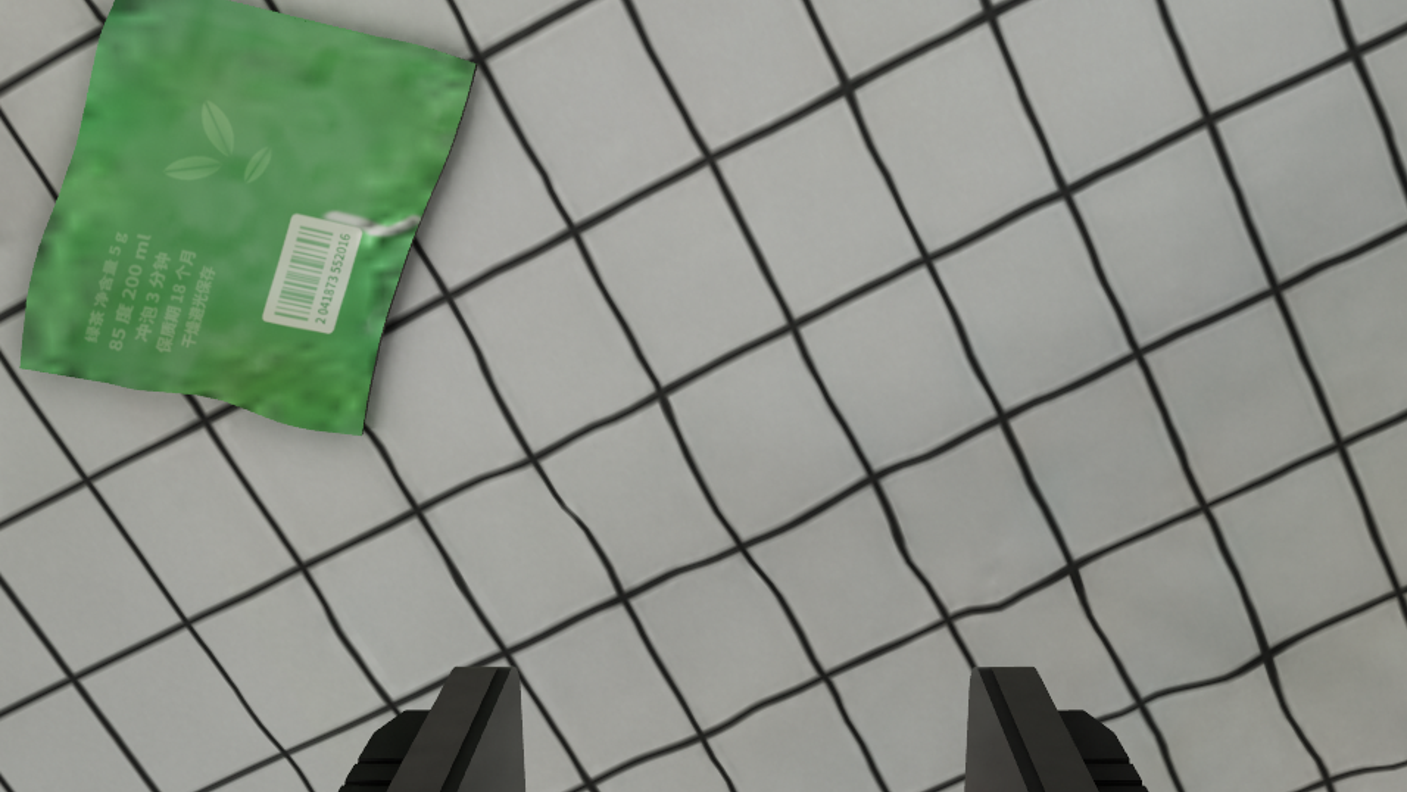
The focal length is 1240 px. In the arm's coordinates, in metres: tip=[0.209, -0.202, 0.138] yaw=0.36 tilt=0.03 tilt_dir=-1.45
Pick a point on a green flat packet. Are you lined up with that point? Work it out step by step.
Green flat packet: at (268, 189)
Going straight down, the gripper lands at: (754, 360)
Gap right in the image: about -0.119 m
Gap up in the image: about 0.045 m
Image right, in the arm's axes = (cos(yaw), sin(yaw)) = (cos(0.36), sin(0.36)) = (0.936, 0.352)
Image up, in the arm's axes = (-sin(yaw), cos(yaw)) = (-0.352, 0.936)
Move = gap right * image right + gap up * image up = -0.119 * (0.936, 0.352) + 0.045 * (-0.352, 0.936) = (-0.127, 0.000) m
Goal = tip + move = (0.209, -0.202) + (-0.127, 0.000) = (0.082, -0.202) m
Distance to move = sqrt((-0.127)^2 + 0.000^2) = 0.127 m
Lined up (within 0.02 m)? 0.127 >= 0.02, so no
